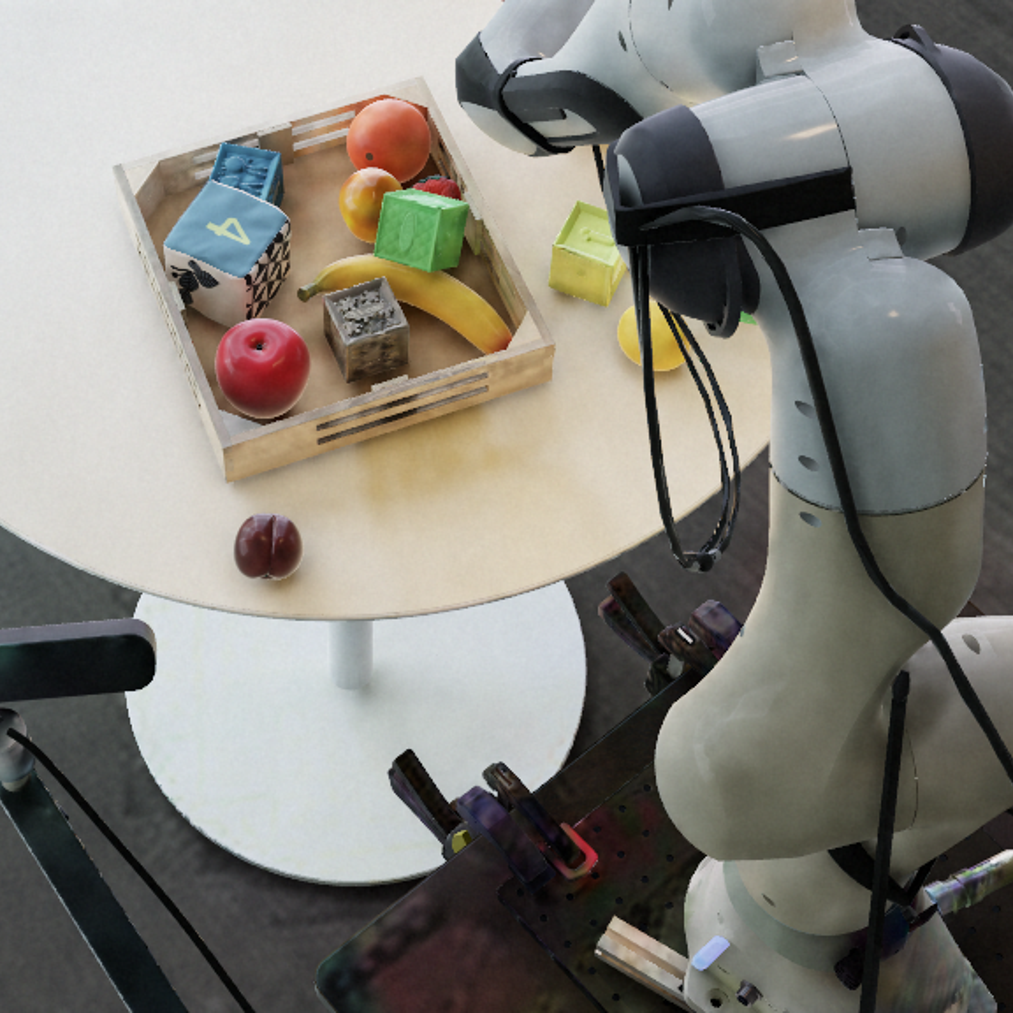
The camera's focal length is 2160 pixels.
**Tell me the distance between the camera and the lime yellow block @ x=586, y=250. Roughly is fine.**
1.8 meters

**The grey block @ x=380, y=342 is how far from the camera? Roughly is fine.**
1.7 meters

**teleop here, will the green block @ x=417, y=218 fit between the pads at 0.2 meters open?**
yes

